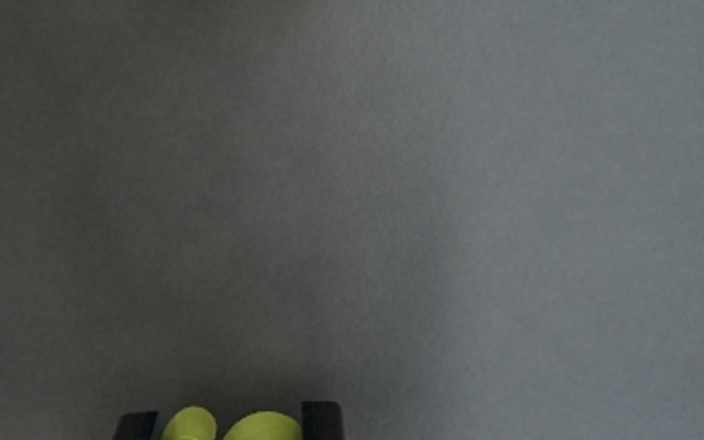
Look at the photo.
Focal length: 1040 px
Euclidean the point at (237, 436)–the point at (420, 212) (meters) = 0.045
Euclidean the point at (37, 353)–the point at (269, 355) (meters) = 0.037
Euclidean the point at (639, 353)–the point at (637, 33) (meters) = 0.053
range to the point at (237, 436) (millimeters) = 163
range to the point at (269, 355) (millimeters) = 172
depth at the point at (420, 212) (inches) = 6.6
